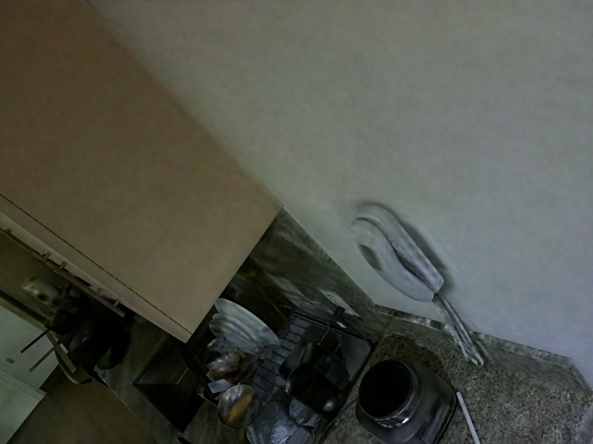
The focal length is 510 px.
The spot at (x=133, y=39) lies at a distance from the telephone handset at (x=362, y=239) of about 47.3cm.
From the dark cylindrical container at (x=329, y=405) to the dark grey round appliance at (x=400, y=402) it is 27.7cm.
The depth of the dark cylindrical container at (x=329, y=405) is 121.5cm.
Seen from the camera, the dark grey round appliance at (x=400, y=402) lies further off than the telephone handset at (x=362, y=239) by about 20.7cm.
A straight line from the spot at (x=385, y=181) to the spot at (x=310, y=332) would be 99.4cm long.
From the lens, the spot at (x=563, y=322) is about 76.0cm away.
